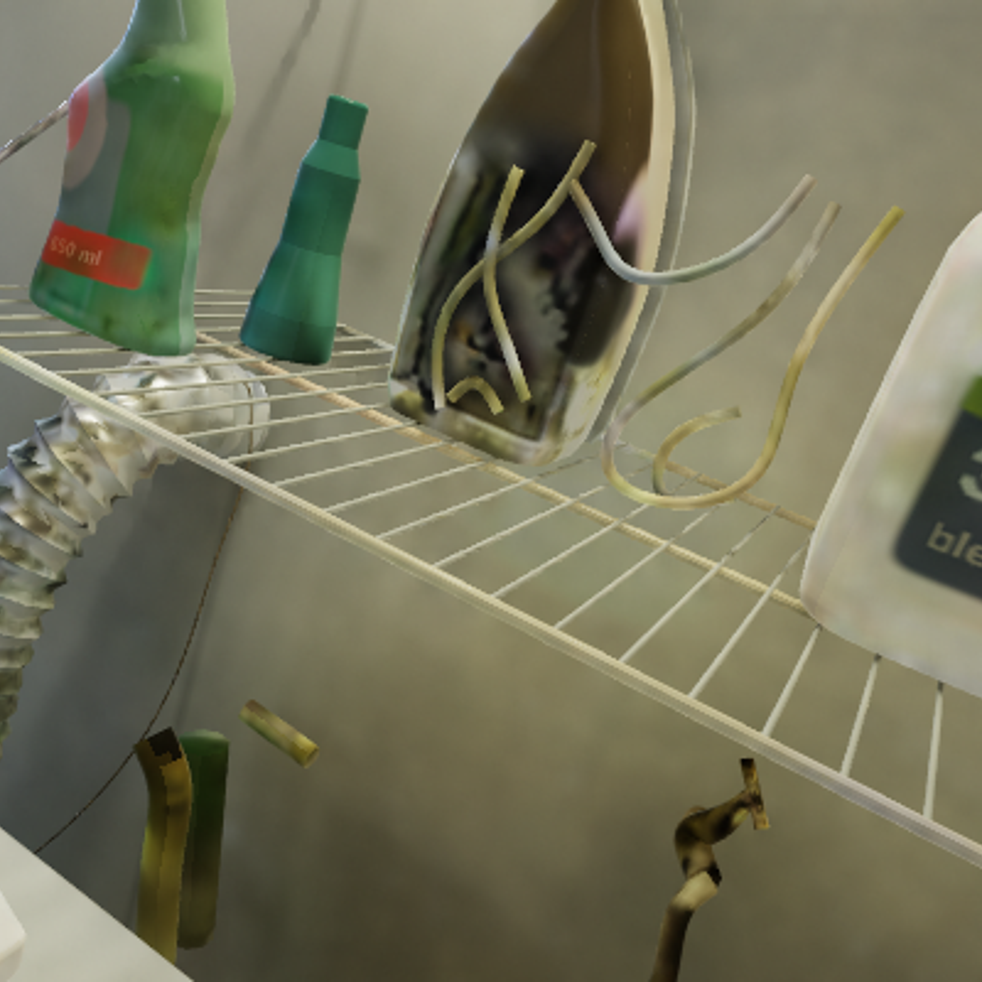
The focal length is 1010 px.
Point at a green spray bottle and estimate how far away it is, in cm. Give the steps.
Location: (136, 249)
Opposite edges: (63, 158), (208, 181)
Apparent span = sqrt((208 - 63)**2 + (181 - 158)**2) = 147 px
Actual span ~ 7.8 cm
Depth = focal length * actual span / apparent span = 1010 * 7.8 / 147 = 53.6 cm
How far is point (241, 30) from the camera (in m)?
0.76
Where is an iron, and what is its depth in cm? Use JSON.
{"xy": [533, 376], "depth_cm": 51.6}
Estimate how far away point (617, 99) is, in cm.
47.8
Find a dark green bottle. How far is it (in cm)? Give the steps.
Location: (288, 317)
Opposite edges: (279, 360), (365, 103)
Apparent span = sqrt((365 - 279)**2 + (360 - 103)**2) = 271 px
Actual span ~ 15.2 cm
Depth = focal length * actual span / apparent span = 1010 * 15.2 / 271 = 56.6 cm
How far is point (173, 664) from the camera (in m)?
0.90
